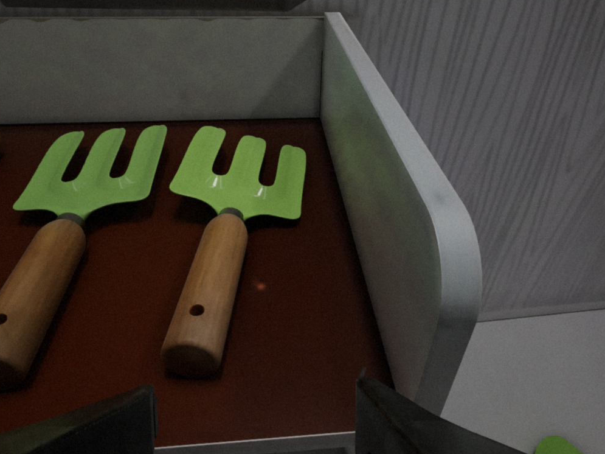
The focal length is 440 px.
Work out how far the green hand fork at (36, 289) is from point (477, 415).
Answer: 19.0 inches
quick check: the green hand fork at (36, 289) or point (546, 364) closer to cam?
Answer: the green hand fork at (36, 289)
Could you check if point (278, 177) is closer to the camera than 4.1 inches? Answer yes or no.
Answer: no
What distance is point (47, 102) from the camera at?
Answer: 12.9 inches
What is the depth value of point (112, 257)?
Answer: 8.7 inches
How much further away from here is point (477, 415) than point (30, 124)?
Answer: 6.5 inches
